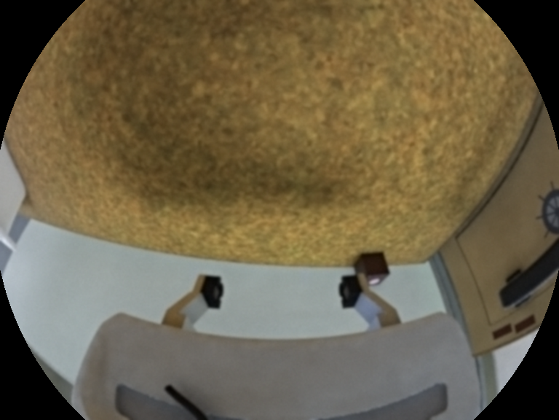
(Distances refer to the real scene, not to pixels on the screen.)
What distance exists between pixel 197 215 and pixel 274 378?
0.16m

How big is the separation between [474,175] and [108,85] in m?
0.35

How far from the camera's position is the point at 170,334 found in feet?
0.23

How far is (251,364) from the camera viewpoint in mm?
62

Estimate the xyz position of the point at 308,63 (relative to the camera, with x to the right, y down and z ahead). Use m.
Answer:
(0.017, -0.084, 0.091)

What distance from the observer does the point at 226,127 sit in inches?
4.73

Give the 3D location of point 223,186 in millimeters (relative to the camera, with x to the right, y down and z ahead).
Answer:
(-47, -20, 157)

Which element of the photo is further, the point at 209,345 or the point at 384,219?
the point at 384,219

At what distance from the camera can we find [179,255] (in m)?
0.24

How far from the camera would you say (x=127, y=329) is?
0.07m

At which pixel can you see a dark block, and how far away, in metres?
(374, 261), 0.229 metres

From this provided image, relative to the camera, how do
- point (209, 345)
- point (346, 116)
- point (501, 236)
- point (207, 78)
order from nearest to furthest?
point (209, 345) < point (207, 78) < point (346, 116) < point (501, 236)

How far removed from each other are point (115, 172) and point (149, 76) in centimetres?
10.1

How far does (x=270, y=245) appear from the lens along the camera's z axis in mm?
220

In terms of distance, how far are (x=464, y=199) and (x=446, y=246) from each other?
0.12m

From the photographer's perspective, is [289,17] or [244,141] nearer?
[289,17]

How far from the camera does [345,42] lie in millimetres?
79

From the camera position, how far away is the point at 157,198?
165 mm
